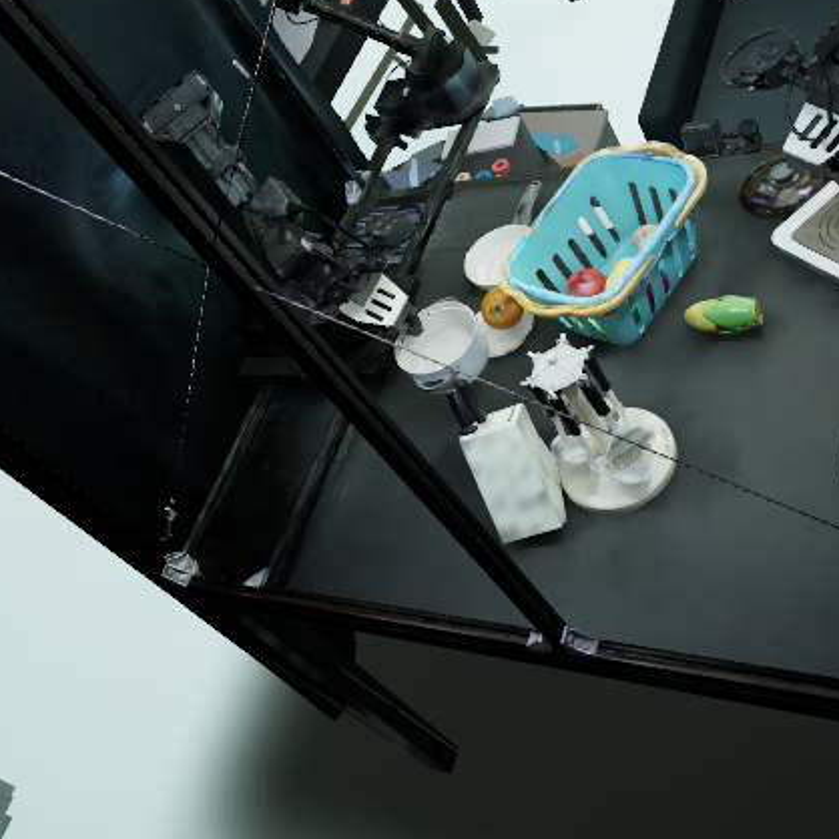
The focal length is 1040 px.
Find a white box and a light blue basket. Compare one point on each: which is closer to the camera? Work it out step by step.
White box: at (520, 466), depth: about 118.1 cm
Light blue basket: at (599, 181), depth: about 139.5 cm
Compare the depths: 118.1 < 139.5
Closer to the camera: white box
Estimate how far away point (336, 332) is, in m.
1.51
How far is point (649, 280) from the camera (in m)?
1.28
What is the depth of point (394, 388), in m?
1.50
